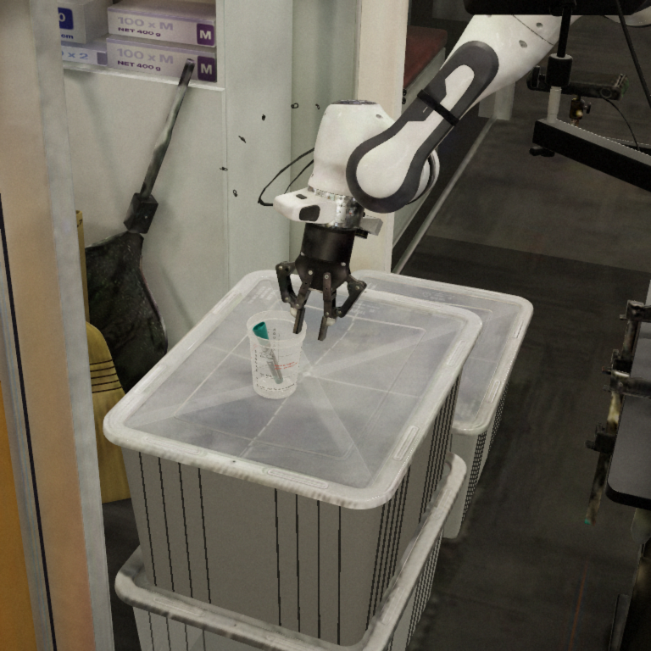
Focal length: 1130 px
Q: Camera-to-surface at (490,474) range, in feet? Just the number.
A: 8.5
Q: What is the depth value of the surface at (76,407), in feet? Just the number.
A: 4.8
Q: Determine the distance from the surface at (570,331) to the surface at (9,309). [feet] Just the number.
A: 6.8
